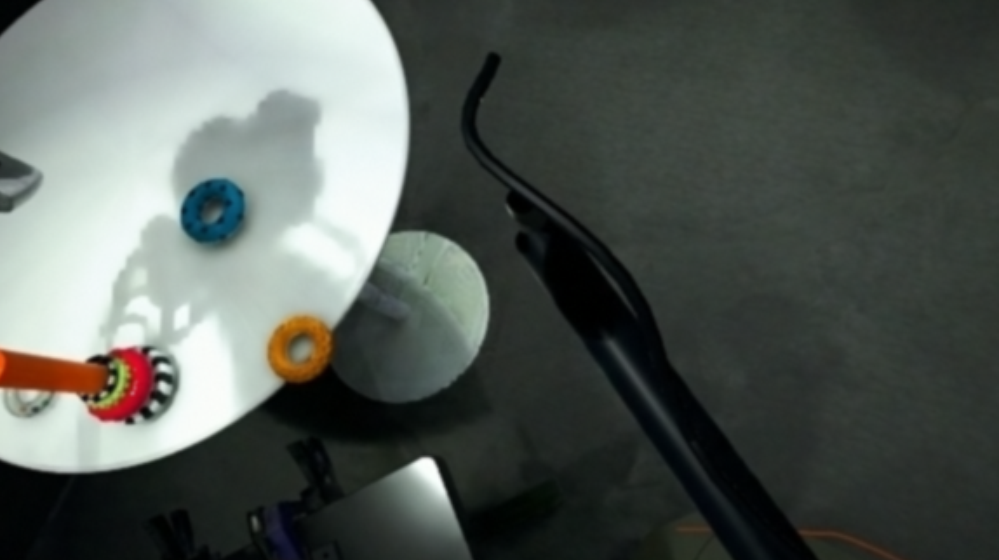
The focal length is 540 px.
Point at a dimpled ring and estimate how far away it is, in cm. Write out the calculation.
Location: (282, 333)
Edge pixels: (300, 316), (300, 382)
Apparent span = 382 − 316 = 66 px
Real span ≈ 8.5 cm
Distance = focal length × real span ÷ apparent span = 540 × 8.5 ÷ 66 = 69.5 cm
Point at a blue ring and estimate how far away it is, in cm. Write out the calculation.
Location: (227, 221)
Edge pixels: (213, 179), (213, 243)
Apparent span = 243 − 179 = 64 px
Real span ≈ 9.6 cm
Distance = focal length × real span ÷ apparent span = 540 × 9.6 ÷ 64 = 81.0 cm
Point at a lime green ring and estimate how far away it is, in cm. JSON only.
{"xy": [122, 380], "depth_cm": 68.1}
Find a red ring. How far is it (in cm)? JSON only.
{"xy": [138, 373], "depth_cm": 69.4}
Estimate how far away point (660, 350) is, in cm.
15.0
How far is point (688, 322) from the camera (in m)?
1.691
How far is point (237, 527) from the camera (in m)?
1.780
